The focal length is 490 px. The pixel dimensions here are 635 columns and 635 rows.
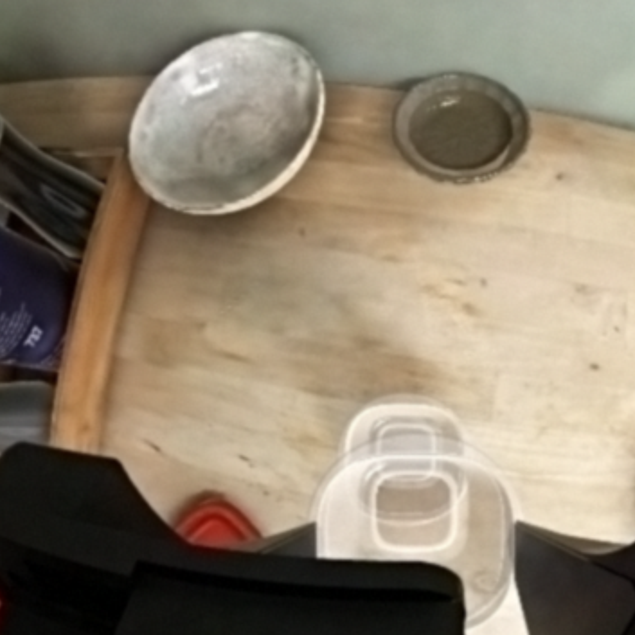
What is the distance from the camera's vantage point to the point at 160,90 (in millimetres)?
340

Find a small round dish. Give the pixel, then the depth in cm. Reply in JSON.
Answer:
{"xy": [465, 114], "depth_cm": 33.0}

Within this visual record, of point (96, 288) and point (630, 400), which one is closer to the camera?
point (630, 400)

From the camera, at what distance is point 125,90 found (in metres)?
0.40

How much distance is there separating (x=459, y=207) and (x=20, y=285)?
29.1cm

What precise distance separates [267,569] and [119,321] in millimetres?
351

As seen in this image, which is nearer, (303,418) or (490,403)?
(490,403)

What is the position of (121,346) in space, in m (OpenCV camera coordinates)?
(-0.148, 0.023, 0.354)

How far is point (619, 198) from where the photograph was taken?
0.30 meters

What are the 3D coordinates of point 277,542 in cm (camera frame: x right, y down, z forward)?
(-1.1, 5.5, 11.3)

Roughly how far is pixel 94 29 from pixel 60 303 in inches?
9.18

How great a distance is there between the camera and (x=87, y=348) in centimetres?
32.2

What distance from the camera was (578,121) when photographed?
32.1cm

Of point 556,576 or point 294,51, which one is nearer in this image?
point 556,576

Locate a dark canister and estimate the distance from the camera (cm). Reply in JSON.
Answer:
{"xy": [27, 312], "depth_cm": 27.0}

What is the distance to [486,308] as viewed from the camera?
31.1 cm

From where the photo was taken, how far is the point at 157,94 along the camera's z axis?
1.114ft

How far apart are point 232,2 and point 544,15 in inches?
8.34

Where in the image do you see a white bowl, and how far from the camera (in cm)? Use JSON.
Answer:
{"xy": [254, 92], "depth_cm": 35.9}

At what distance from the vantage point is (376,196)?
13.32 inches
